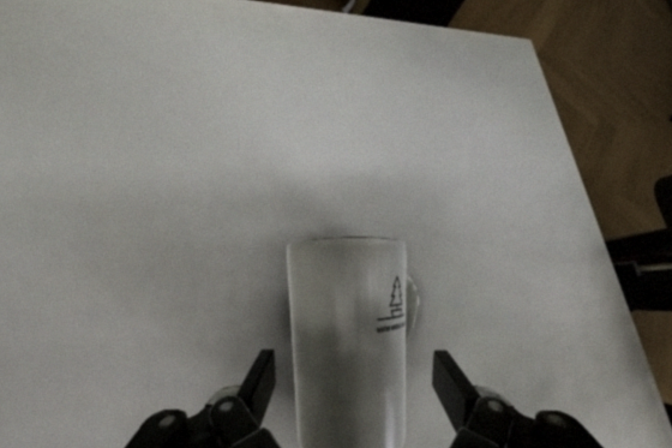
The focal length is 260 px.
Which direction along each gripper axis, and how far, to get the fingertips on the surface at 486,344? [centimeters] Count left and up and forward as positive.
-13.3, -4.7, 9.2
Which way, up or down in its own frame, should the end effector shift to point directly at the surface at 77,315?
up
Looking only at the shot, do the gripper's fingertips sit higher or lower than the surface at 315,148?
Lower
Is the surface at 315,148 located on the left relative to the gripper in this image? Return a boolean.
True
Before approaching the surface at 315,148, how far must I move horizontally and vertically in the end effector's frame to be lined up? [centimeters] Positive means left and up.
3.2, 13.9
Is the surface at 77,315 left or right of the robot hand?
left
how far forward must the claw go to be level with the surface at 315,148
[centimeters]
11.5
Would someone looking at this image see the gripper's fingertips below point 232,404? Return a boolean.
False
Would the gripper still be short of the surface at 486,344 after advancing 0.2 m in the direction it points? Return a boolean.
False
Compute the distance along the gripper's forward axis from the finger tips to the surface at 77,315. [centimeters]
2.2
